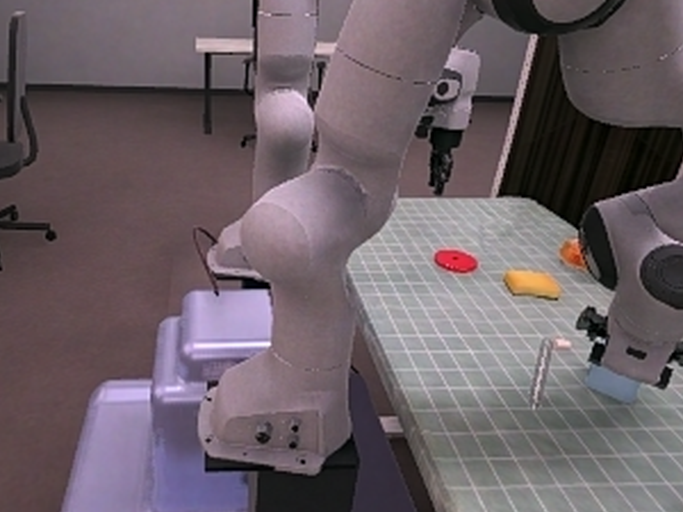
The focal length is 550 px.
- Measured from the camera, is pixel (440, 374) farther than pixel (372, 258)? Return a boolean.
- false
- How far do you reckon pixel (221, 276) is from pixel (442, 324)?
- ~0.46 m
- Say which is nearer to the lens: pixel (563, 167) or pixel (221, 276).
- pixel (221, 276)
- Determine whether pixel (590, 180) is positioned farther from the camera than pixel (474, 292). Return a boolean.
- true
- distance from camera to pixel (442, 324)?
- ~1.11 m
